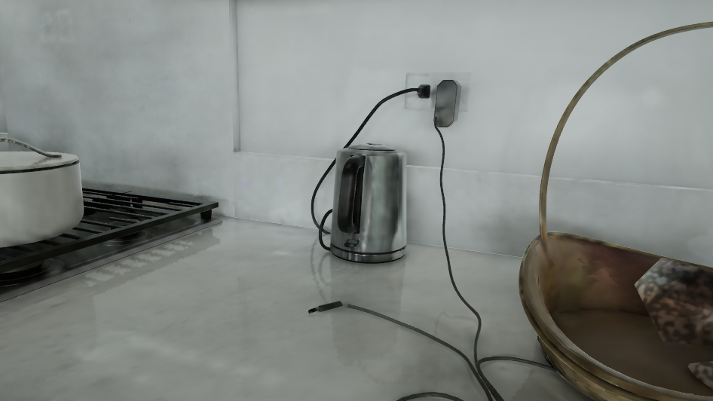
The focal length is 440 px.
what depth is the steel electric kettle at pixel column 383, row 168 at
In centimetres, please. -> 71.3
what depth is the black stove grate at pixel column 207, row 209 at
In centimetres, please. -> 91.9
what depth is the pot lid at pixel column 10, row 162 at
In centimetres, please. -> 63.4
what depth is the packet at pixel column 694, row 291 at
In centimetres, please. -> 46.7
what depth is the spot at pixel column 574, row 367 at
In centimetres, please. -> 34.8
